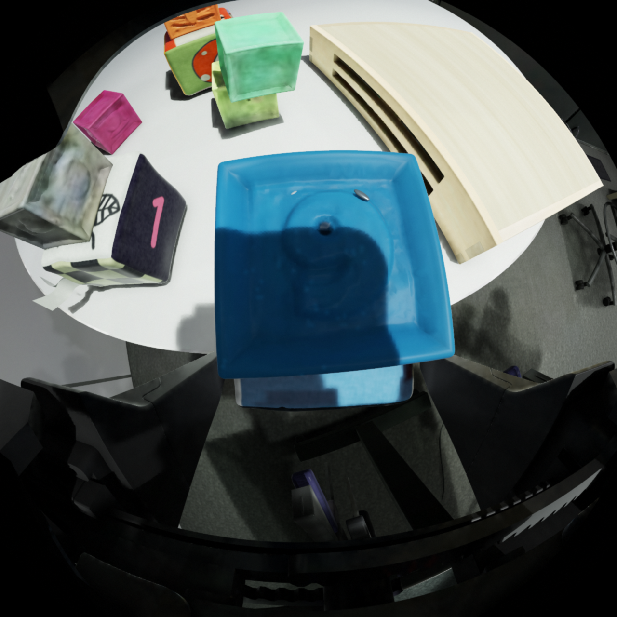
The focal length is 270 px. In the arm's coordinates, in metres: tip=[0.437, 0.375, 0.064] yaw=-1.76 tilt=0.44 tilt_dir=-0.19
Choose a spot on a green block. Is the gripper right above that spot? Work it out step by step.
Green block: at (248, 53)
Where the gripper would land: (317, 354)
Error right in the image ≈ -0.044 m
Error up in the image ≈ 0.193 m
Image right, in the arm's axes = (cos(yaw), sin(yaw)) = (cos(-1.76), sin(-1.76)) = (-0.188, -0.982)
Image up, in the arm's axes = (-sin(yaw), cos(yaw)) = (0.982, -0.188)
Move = error right × image right + error up × image up = -0.044 × (-0.188, -0.982) + 0.193 × (0.982, -0.188) = (0.198, 0.007) m
Goal = tip + move = (0.437, 0.375) + (0.198, 0.007) = (0.635, 0.382) m
Length of the move = √(0.198² + 0.007²) = 0.198 m
Lined up (within 0.02 m)? 0.198 ≥ 0.02, so no
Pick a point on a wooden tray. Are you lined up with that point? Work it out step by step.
Wooden tray: at (467, 138)
Where the gripper would land: (317, 354)
Error right in the image ≈ 0.124 m
Error up in the image ≈ 0.162 m
Image right, in the arm's axes = (cos(yaw), sin(yaw)) = (cos(-1.76), sin(-1.76)) = (-0.188, -0.982)
Image up, in the arm's axes = (-sin(yaw), cos(yaw)) = (0.982, -0.188)
Move = error right × image right + error up × image up = 0.124 × (-0.188, -0.982) + 0.162 × (0.982, -0.188) = (0.136, -0.152) m
Goal = tip + move = (0.437, 0.375) + (0.136, -0.152) = (0.573, 0.223) m
Length of the move = √(0.136² + (-0.152)²) = 0.204 m
Lined up (within 0.02 m)? 0.204 ≥ 0.02, so no
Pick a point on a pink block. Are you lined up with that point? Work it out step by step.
Pink block: at (95, 120)
Where the gripper would land: (317, 354)
Error right in the image ≈ -0.220 m
Error up in the image ≈ 0.224 m
Image right, in the arm's axes = (cos(yaw), sin(yaw)) = (cos(-1.76), sin(-1.76)) = (-0.188, -0.982)
Image up, in the arm's axes = (-sin(yaw), cos(yaw)) = (0.982, -0.188)
Move = error right × image right + error up × image up = -0.220 × (-0.188, -0.982) + 0.224 × (0.982, -0.188) = (0.261, 0.174) m
Goal = tip + move = (0.437, 0.375) + (0.261, 0.174) = (0.698, 0.549) m
Length of the move = √(0.261² + 0.174²) = 0.314 m
Lined up (within 0.02 m)? 0.314 ≥ 0.02, so no
